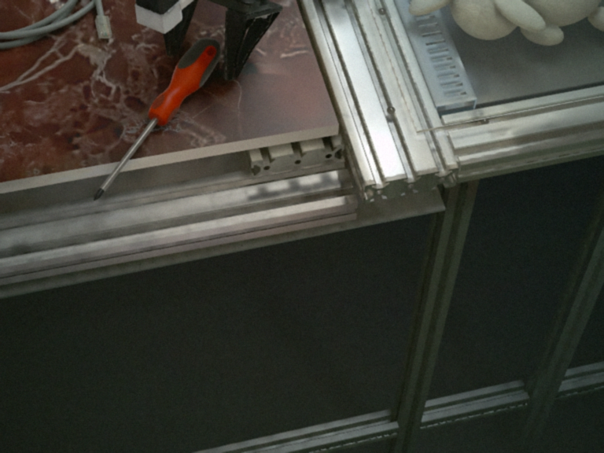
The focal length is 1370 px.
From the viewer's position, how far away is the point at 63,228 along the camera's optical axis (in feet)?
4.115

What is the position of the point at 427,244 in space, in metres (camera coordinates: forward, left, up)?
(1.443, -0.132, -0.020)

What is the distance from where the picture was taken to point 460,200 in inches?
53.34

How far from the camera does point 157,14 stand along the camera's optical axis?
1175mm

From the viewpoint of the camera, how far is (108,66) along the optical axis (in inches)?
51.33

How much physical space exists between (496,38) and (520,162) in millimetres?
124

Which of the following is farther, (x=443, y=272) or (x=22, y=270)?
(x=443, y=272)

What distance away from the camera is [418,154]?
1.258 m

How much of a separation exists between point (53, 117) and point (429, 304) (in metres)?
0.477

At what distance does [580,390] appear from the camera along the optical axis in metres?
1.831

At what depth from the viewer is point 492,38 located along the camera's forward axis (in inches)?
51.41

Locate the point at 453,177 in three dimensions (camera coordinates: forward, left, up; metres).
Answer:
(1.270, -0.141, 0.046)

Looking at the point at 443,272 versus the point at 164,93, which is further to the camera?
the point at 443,272

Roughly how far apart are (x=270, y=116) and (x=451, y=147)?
17.1cm

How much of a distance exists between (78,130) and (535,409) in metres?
0.819

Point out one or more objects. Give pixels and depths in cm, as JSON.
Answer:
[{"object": "orange screwdriver", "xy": [191, 79], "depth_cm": 126.7}, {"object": "grey ethernet cable", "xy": [57, 16], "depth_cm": 132.4}]

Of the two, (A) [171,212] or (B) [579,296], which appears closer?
(A) [171,212]

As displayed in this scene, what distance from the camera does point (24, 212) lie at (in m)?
1.263
